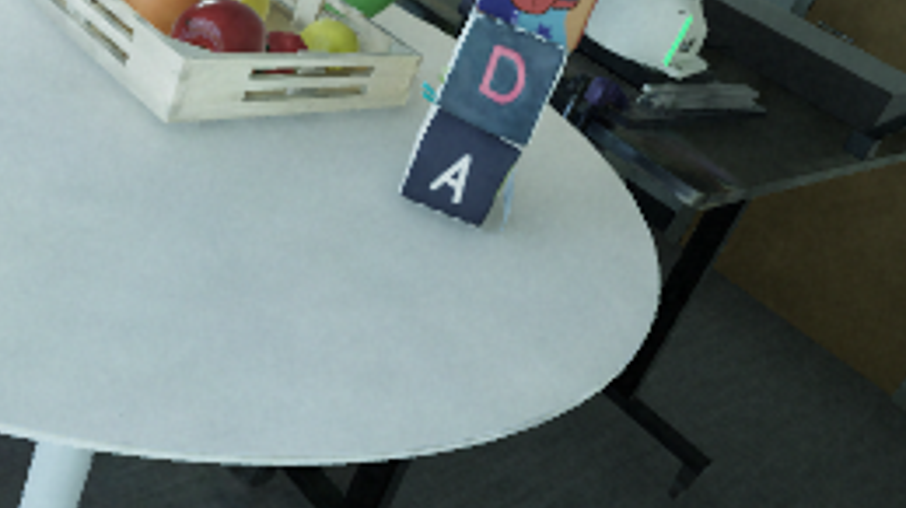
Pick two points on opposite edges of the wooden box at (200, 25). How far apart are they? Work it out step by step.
Physical size ≈ 33.6 cm
Edges: (35, 5), (415, 51)
Size in pixels = √((415 - 35)² + (51 - 5)²) = 383 px
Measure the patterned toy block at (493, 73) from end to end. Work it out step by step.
Physical size ≈ 8.4 cm
Edges: (472, 123), (516, 24)
Size in pixels = √((516 - 472)² + (123 - 24)²) = 108 px
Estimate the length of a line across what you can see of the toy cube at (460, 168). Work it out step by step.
Physical size ≈ 8.6 cm
Edges: (413, 149), (513, 189)
Size in pixels = √((513 - 413)² + (189 - 149)²) = 108 px
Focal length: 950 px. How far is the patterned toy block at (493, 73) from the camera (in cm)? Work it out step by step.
Depth = focal length × physical size / size in pixels = 950 × 8.4 / 108 = 73.9 cm
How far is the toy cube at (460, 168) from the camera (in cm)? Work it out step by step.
Depth = focal length × physical size / size in pixels = 950 × 8.6 / 108 = 75.6 cm
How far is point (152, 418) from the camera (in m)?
0.461
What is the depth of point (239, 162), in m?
0.717
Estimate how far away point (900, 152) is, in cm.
174.9
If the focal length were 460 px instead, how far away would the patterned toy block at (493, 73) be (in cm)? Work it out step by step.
Depth = focal length × physical size / size in pixels = 460 × 8.4 / 108 = 35.8 cm
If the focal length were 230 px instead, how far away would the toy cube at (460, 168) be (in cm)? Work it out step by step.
Depth = focal length × physical size / size in pixels = 230 × 8.6 / 108 = 18.3 cm
